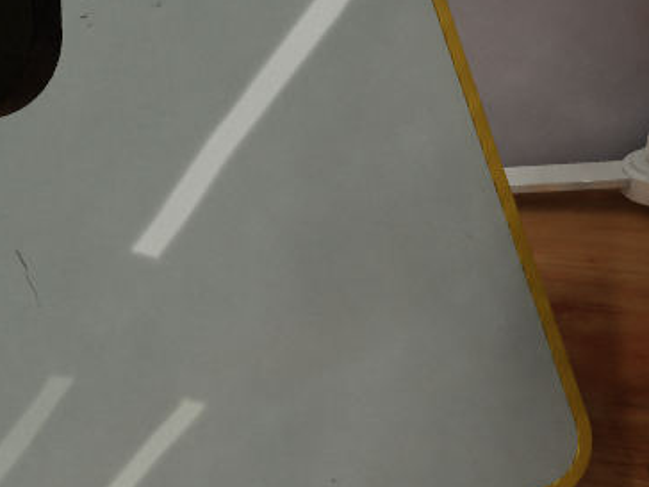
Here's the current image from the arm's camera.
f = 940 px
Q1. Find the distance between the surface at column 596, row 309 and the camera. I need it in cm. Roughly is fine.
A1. 53 cm

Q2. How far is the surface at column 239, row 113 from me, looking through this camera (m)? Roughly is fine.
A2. 0.36 m

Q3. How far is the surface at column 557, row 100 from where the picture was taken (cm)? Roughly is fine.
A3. 65 cm

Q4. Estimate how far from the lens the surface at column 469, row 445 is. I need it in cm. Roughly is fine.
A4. 37 cm

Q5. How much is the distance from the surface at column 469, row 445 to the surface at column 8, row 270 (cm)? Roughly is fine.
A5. 19 cm

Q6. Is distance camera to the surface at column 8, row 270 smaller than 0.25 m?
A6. No

